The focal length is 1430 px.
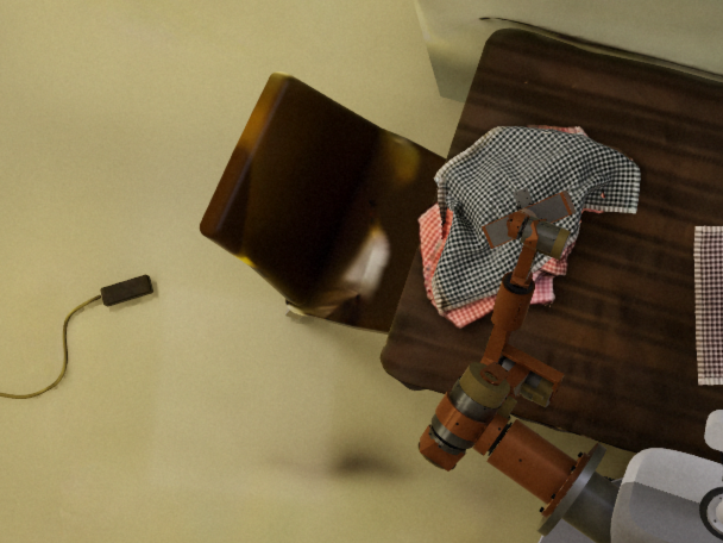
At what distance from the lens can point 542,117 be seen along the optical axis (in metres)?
2.841

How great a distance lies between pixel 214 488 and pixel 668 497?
165.4 cm

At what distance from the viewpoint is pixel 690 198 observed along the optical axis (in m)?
2.771

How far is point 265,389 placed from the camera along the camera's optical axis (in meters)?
3.553

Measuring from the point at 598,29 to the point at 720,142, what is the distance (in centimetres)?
31.9

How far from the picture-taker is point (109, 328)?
363.9 centimetres

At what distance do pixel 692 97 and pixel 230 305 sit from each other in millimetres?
1329

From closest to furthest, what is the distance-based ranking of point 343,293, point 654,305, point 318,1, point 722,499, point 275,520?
point 722,499 < point 654,305 < point 343,293 < point 275,520 < point 318,1

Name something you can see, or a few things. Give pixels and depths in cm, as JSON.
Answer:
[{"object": "red checked towel", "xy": [435, 243], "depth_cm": 279.7}]

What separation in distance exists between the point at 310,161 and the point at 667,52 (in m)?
0.739

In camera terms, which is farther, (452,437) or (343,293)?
(343,293)

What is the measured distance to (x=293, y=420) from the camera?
3529 mm

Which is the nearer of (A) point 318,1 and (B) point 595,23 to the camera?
(B) point 595,23

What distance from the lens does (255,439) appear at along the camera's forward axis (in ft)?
11.591

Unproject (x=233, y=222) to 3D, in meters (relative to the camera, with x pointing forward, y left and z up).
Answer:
(2.810, 0.252, 0.097)

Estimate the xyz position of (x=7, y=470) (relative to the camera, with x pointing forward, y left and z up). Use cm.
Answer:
(360.7, 90.1, -50.8)

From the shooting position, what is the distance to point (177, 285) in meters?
3.635

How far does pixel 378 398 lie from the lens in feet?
11.514
